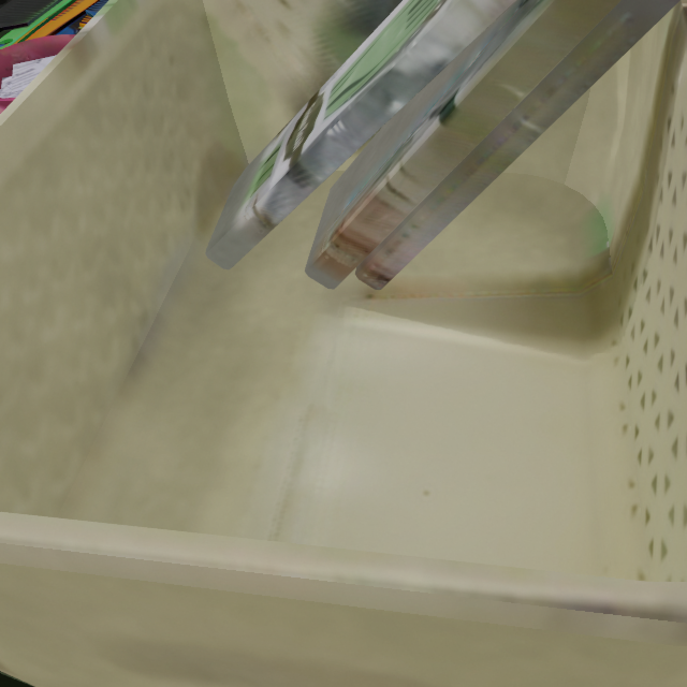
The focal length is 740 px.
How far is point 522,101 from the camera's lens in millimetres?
235

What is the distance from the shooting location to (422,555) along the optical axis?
0.221 metres

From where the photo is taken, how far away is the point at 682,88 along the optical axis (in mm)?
202

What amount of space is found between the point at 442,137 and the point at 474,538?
13.0cm

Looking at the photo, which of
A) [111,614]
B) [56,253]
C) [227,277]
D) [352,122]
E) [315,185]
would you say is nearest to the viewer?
[111,614]

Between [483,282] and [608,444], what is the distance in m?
0.092

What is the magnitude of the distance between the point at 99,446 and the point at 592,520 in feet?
0.533

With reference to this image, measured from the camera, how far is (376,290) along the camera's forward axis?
30.6 centimetres

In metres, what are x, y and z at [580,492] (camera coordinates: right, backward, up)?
(0.074, -0.230, -0.047)

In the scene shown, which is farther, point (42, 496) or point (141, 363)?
point (141, 363)

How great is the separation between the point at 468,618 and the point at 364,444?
151 millimetres

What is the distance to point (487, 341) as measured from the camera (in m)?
0.279

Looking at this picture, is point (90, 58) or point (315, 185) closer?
point (90, 58)

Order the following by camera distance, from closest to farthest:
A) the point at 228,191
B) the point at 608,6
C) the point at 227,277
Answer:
the point at 608,6, the point at 227,277, the point at 228,191

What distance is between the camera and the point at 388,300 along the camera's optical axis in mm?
301

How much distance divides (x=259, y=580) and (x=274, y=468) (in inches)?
5.73

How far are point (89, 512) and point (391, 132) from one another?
0.591 feet

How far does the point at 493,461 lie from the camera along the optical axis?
0.792 ft

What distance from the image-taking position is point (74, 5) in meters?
0.560

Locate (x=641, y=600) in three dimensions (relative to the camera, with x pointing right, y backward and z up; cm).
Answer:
(3.8, -9.3, -3.2)

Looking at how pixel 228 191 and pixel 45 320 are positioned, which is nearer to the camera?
pixel 45 320

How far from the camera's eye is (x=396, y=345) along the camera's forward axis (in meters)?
0.282

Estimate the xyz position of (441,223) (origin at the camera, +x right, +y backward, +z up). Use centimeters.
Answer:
(3.6, -27.1, 4.4)
